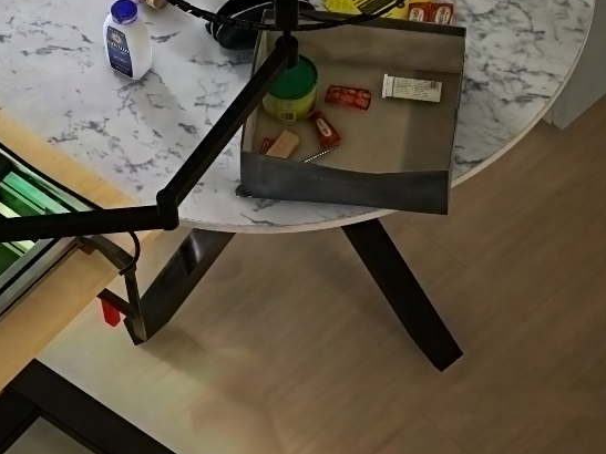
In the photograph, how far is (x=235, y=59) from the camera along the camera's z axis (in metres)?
3.65

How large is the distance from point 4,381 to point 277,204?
0.51 metres

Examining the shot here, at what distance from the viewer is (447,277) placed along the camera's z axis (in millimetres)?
4286

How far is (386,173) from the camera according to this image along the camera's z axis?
3.38 metres

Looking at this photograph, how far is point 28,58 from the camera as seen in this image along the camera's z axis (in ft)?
12.00

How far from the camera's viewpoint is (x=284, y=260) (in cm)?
431.0

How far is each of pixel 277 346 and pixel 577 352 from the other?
533 mm

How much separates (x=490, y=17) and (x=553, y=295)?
0.74 meters

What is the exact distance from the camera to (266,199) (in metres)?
3.50

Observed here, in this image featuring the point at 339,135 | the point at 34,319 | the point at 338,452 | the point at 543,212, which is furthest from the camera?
the point at 543,212

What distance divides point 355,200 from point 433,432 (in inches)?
29.64

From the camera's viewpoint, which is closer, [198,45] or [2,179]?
[2,179]

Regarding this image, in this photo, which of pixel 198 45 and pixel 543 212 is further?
pixel 543 212

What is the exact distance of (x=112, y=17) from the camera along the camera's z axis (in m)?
3.54

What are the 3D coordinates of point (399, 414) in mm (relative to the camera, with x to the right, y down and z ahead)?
(168, 328, 4121)

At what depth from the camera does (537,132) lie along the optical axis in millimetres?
4475

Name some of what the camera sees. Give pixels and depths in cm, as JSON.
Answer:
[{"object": "small white tube", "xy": [427, 88], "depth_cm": 357.5}, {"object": "green lidded jar", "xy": [283, 113], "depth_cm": 355.9}, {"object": "blue capped bottle", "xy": [126, 49], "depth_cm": 356.8}, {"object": "red sachet", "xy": [327, 130], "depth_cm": 355.5}]

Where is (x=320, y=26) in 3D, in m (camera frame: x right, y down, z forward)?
(0.025, -0.278, 3.261)
